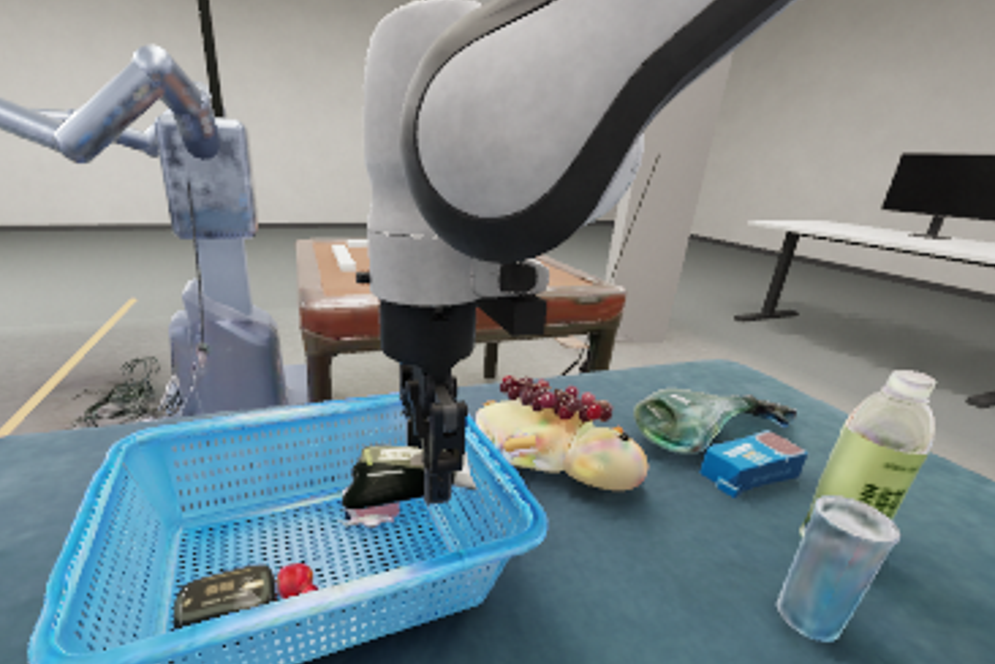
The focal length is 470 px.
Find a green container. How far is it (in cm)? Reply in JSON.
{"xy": [678, 423], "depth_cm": 62.5}
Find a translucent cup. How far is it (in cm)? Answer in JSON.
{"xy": [833, 564], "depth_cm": 37.9}
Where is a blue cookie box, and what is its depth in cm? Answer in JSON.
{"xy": [770, 458], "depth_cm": 59.2}
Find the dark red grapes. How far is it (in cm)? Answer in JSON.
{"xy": [515, 387], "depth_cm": 60.8}
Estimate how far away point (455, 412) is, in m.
0.327
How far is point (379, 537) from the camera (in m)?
0.491
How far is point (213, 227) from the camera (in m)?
1.436
